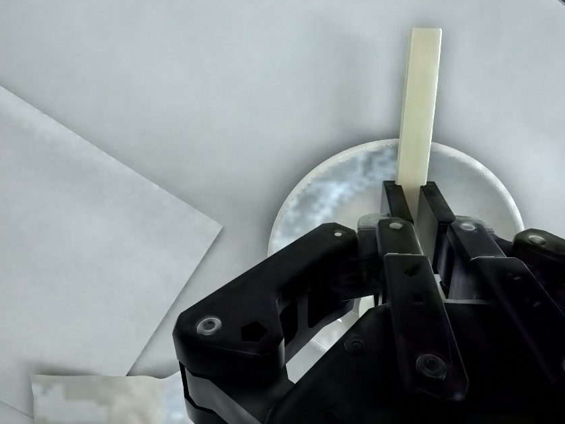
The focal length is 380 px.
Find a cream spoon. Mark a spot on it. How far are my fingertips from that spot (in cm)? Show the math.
Where the fingertips would meet: at (406, 202), depth ≈ 16.7 cm
Cream spoon: at (426, 46), depth ≈ 14.2 cm
Forward = object depth − fingertip depth = 14.2 − 16.7 = -2.5 cm
Right of the fingertips ≈ 0.3 cm
Down from the fingertips ≈ -5.9 cm
Straight-line distance = √(forward² + right² + down²) = √((-2.5)² + 0.3² + (-5.9)²) = 6.4 cm
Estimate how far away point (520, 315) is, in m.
0.080
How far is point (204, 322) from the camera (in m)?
0.081
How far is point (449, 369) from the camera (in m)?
0.068
